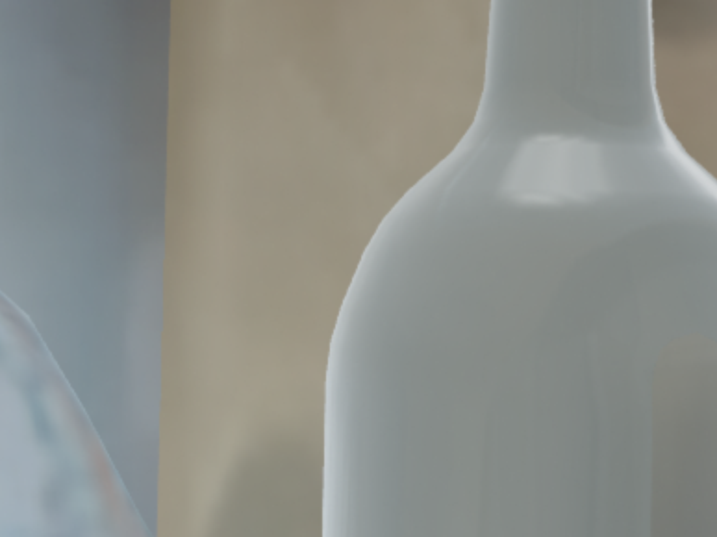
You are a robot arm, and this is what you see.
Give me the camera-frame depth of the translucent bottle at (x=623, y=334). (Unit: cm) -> The camera is 19.5 centimetres from the translucent bottle at (x=623, y=334).
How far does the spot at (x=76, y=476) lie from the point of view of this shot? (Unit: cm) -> Roughly 24.7 centimetres.
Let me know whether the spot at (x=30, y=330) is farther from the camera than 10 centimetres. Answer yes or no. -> Yes
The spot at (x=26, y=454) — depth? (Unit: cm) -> It's about 23.7 centimetres away.
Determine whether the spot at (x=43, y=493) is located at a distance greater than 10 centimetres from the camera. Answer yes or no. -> Yes
